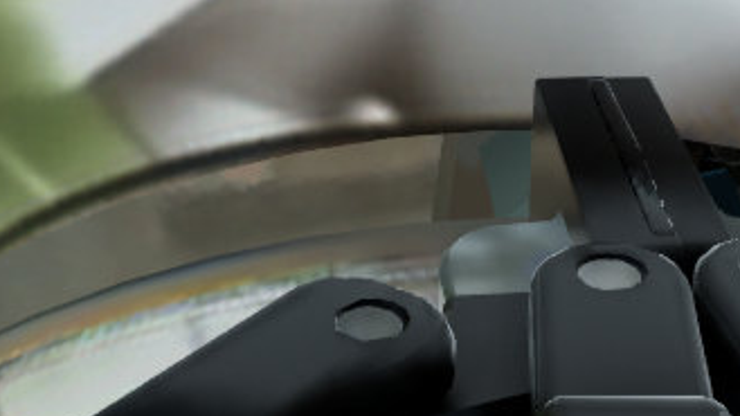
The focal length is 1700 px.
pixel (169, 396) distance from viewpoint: 11.3 cm
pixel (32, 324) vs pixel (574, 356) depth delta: 7.0 cm
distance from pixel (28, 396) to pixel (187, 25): 4.4 cm
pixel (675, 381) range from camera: 11.4 cm
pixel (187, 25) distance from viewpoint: 18.6 cm
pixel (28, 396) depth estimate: 17.7 cm
